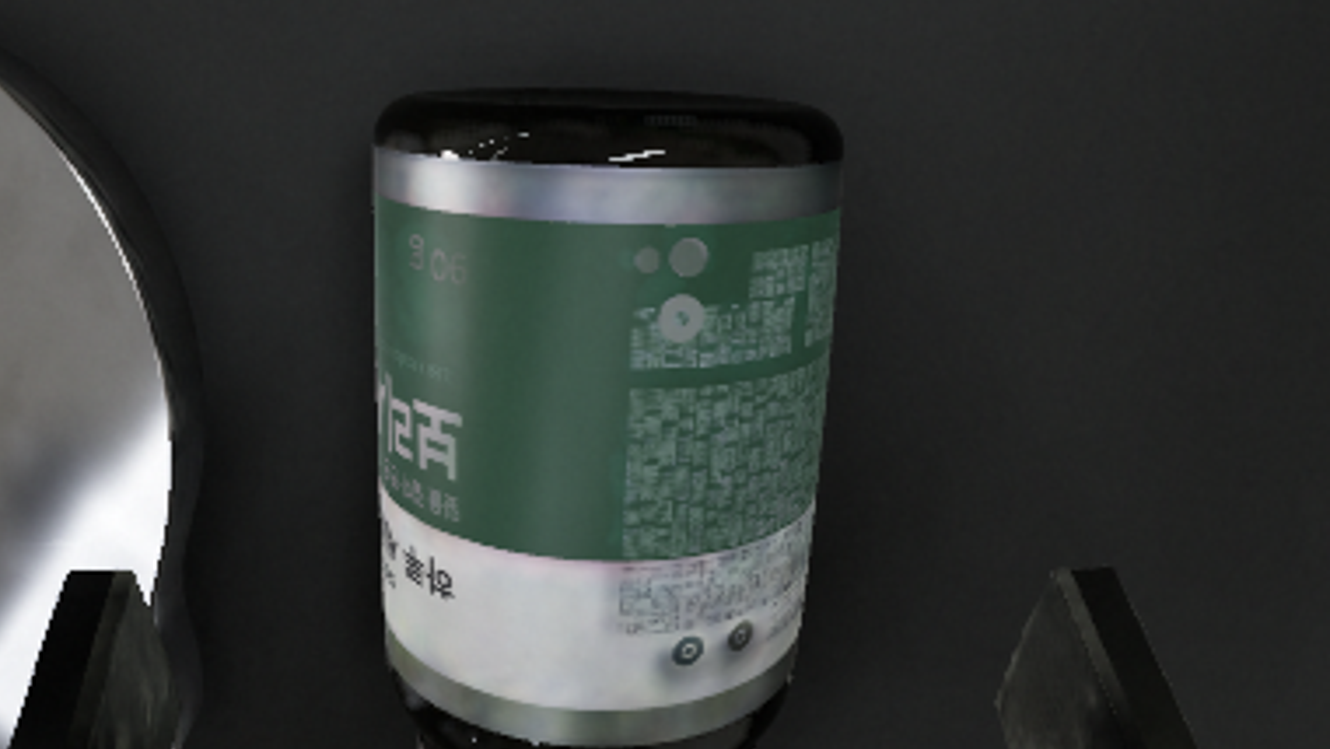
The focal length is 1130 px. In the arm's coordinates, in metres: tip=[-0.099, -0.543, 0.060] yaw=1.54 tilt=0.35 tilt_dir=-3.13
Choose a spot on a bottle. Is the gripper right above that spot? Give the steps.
Bottle: pixel (565, 540)
Spot straight below the gripper: (593, 488)
Gap right in the image: about -0.003 m
Gap up in the image: about -0.007 m
Image right, in the arm's axes = (cos(yaw), sin(yaw)) = (cos(1.54), sin(1.54)) = (0.031, 1.000)
Image up, in the arm's axes = (-sin(yaw), cos(yaw)) = (-1.000, 0.031)
Move = gap right * image right + gap up * image up = -0.003 * (0.031, 1.000) + (-0.007) * (-1.000, 0.031) = (0.007, -0.003) m
Goal = tip + move = (-0.099, -0.543) + (0.007, -0.003) = (-0.092, -0.546) m
Distance to move = sqrt(0.007^2 + (-0.003)^2) = 0.008 m
Lined up (within 0.02 m)? 0.008 < 0.02, so yes
